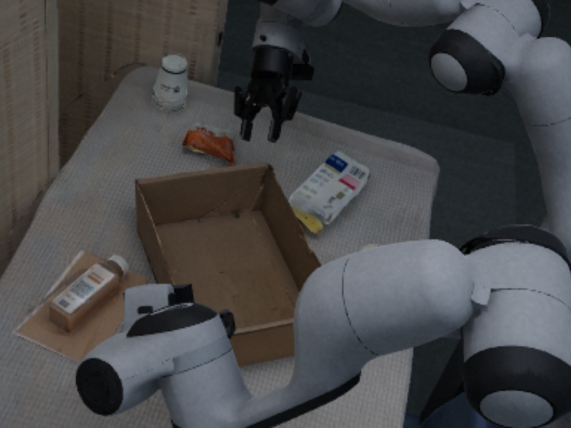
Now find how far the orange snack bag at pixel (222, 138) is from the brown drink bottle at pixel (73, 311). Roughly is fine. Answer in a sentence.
distance from the brown drink bottle at pixel (73, 311) to the orange snack bag at pixel (222, 138) is roughly 0.6 m
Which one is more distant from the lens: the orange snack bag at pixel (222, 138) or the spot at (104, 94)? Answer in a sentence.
Comparing the spot at (104, 94) and the orange snack bag at pixel (222, 138), the more distant object is the spot at (104, 94).
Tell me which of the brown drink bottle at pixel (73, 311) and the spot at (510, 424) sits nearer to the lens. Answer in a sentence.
The brown drink bottle at pixel (73, 311) and the spot at (510, 424) differ in depth, and the closer of them is the spot at (510, 424).
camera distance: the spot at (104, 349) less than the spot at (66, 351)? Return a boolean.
true
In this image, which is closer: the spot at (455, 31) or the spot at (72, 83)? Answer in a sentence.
Looking at the spot at (455, 31) and the spot at (72, 83), what sits nearer the lens is the spot at (455, 31).
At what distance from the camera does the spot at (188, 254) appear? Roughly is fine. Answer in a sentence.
Measured from the camera, the spot at (188, 254) is 1.7 m away.
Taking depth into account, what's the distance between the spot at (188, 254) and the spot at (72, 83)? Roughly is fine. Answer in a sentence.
The distance of the spot at (188, 254) from the spot at (72, 83) is about 0.7 m.
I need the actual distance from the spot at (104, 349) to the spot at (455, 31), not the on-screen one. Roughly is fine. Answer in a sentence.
A straight line from the spot at (104, 349) to the spot at (455, 31) would be 0.7 m long.
